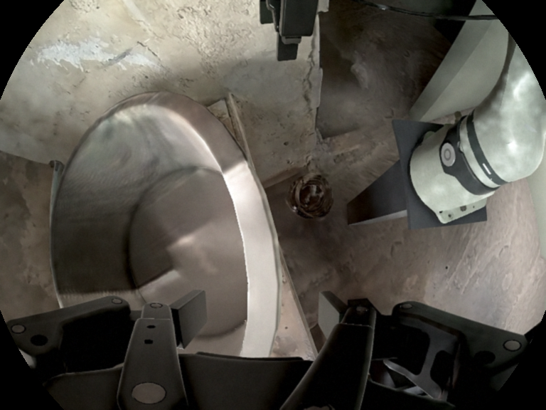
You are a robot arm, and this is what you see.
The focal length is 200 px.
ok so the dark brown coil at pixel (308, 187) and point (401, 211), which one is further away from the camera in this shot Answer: the dark brown coil at pixel (308, 187)
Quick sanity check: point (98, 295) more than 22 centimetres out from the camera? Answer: yes
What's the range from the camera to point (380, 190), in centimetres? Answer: roughly 59.8 centimetres
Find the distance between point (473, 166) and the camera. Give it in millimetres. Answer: roughly 163 millimetres
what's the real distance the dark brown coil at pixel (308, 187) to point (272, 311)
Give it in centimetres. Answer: roughly 103.7 centimetres
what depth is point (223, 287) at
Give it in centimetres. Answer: roughly 35.8 centimetres
